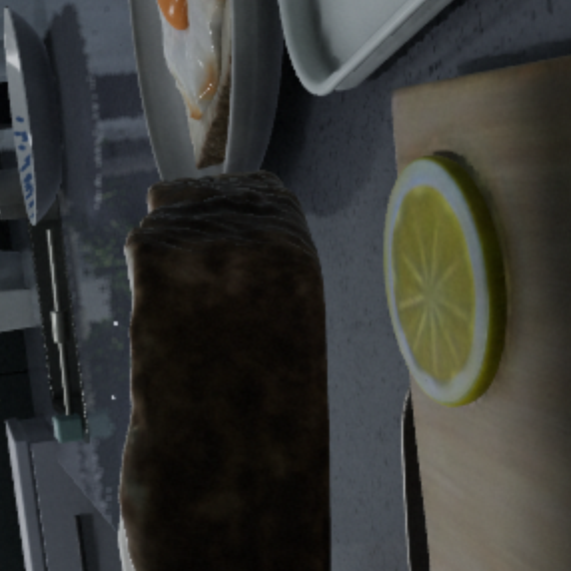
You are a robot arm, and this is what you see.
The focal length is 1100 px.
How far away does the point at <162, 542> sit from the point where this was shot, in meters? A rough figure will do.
0.09 meters from the camera.

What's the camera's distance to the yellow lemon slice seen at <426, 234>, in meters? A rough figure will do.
I'd estimate 0.26 meters.

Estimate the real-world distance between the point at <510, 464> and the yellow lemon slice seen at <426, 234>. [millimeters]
Estimated: 56 millimeters.

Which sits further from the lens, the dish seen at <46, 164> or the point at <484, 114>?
The dish seen at <46, 164> sits farther back.

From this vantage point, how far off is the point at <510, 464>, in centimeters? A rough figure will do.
I'd estimate 24 centimeters.

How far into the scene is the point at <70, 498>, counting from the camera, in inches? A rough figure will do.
The camera is 78 inches from the point at <70, 498>.

